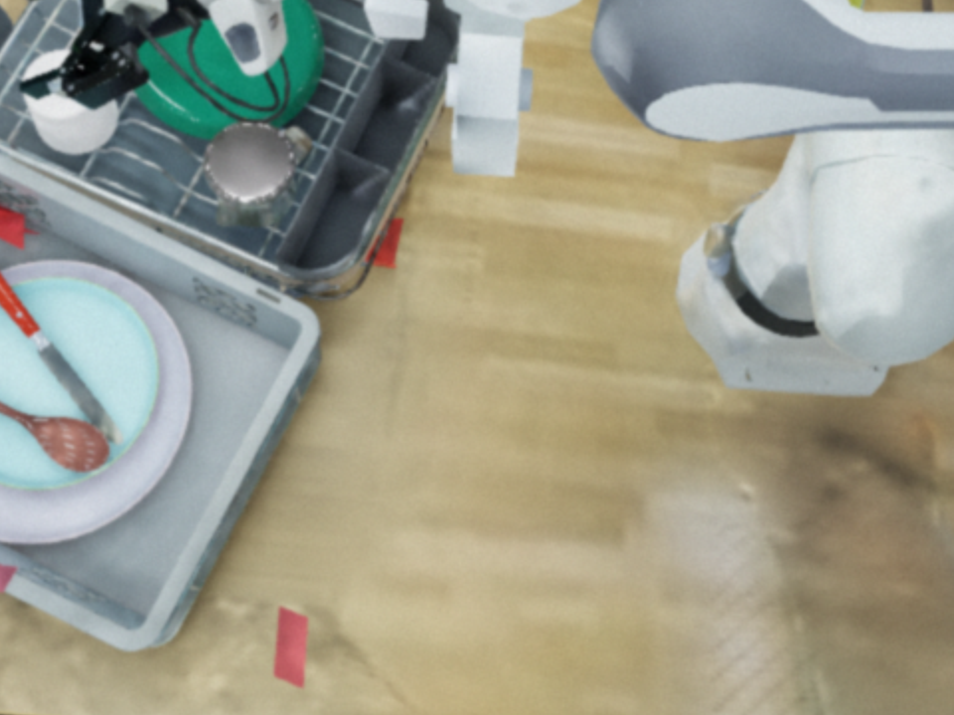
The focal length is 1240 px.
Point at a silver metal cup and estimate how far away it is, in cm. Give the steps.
Pixel: (261, 183)
Edges: (204, 173), (294, 173)
Span in the image = 294 - 204 = 90 px
Physical span: about 7.4 cm
Depth = focal length * physical span / span in the image = 1240 * 7.4 / 90 = 102.0 cm
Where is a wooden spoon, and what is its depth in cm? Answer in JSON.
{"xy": [68, 441], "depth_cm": 107.6}
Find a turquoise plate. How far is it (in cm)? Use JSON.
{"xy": [124, 376], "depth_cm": 110.4}
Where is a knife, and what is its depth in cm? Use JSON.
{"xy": [98, 414], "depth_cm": 108.5}
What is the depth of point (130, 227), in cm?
103.7
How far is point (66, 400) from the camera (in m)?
1.090
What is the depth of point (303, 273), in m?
1.013
